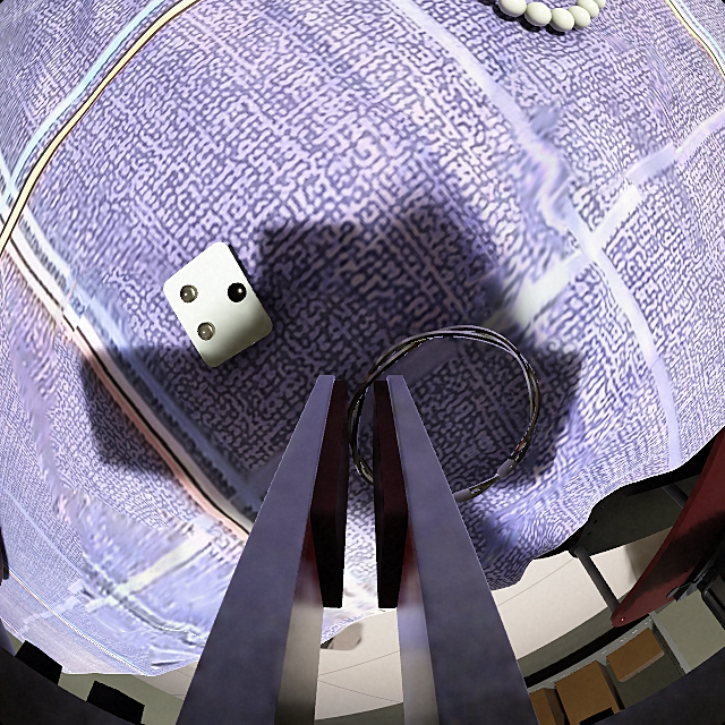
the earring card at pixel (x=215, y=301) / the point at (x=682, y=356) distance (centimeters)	16.5
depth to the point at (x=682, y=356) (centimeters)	9.5
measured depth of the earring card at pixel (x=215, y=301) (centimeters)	9.2
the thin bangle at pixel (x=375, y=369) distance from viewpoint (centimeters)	7.4
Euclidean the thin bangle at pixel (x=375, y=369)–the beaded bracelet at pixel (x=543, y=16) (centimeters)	12.7
